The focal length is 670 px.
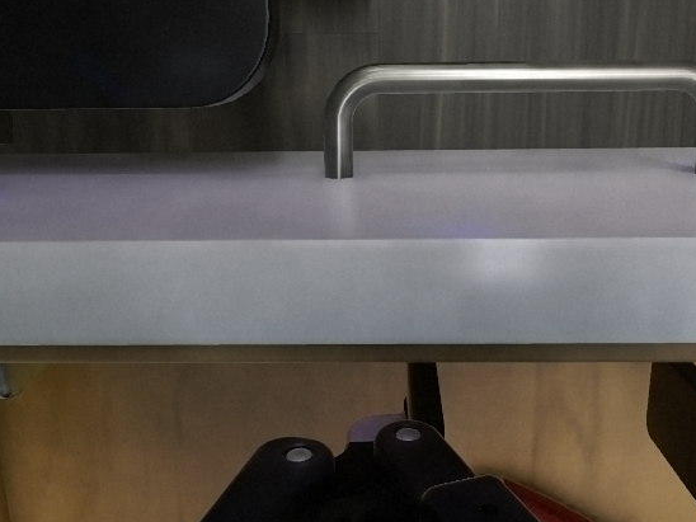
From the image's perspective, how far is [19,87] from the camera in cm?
17.6

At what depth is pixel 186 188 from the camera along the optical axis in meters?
0.171

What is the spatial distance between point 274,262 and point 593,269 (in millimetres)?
52

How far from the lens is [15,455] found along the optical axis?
24.6cm

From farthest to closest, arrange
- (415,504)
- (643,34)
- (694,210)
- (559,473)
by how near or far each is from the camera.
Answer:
(643,34)
(559,473)
(694,210)
(415,504)

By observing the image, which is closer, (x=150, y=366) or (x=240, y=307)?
(x=240, y=307)

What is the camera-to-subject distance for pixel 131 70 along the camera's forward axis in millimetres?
173

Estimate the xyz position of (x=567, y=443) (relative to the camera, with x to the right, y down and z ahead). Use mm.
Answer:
(76, 64, 230)

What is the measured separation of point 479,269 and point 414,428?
3.3 cm

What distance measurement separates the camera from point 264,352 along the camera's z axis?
140mm

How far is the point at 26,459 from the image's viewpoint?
9.68 inches

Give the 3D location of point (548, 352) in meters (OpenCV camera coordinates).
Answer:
(0.041, 0.019, 0.136)

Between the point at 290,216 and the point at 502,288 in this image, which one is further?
the point at 290,216

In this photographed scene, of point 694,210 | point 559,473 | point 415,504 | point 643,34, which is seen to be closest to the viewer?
point 415,504

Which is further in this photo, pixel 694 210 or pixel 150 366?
pixel 150 366

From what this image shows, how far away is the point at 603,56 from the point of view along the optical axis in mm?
864

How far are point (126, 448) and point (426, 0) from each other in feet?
2.494

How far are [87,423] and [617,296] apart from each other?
0.642ft

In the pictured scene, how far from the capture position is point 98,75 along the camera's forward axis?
17.4 centimetres

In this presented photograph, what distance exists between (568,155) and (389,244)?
14.4cm

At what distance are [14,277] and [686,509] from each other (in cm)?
22.9

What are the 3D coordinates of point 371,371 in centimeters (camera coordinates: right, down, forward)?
(0.8, 3.8, 22.8)

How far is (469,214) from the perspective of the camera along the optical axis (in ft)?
0.425
